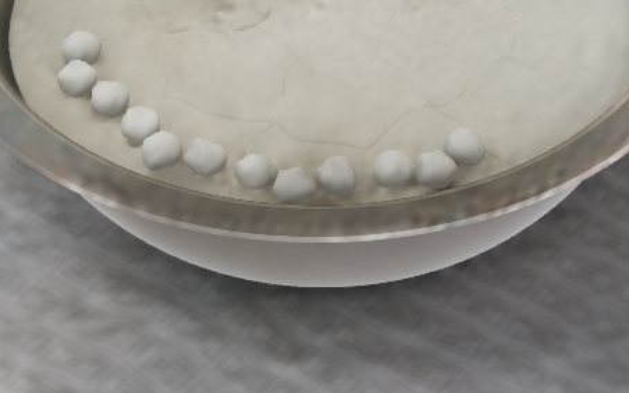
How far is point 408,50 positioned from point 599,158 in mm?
50

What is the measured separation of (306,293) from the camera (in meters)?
0.658

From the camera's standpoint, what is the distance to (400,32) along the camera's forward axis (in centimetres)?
66.4

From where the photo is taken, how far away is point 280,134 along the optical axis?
2.126 feet

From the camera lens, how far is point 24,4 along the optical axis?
674 mm

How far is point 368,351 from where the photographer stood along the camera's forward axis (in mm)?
649

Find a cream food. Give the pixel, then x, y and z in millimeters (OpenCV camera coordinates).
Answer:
(319,24), at (1, -29, 666)

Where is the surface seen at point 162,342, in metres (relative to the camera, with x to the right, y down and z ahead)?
(-0.025, 0.024, 0.651)

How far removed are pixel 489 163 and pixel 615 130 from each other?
2.4 cm

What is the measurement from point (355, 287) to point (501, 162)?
0.118 ft

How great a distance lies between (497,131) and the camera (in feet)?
2.121

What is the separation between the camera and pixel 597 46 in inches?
26.07

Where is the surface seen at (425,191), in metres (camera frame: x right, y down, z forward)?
(0.018, -0.001, 0.636)

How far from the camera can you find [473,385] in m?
0.643

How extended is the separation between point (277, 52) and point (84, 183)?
0.053 metres
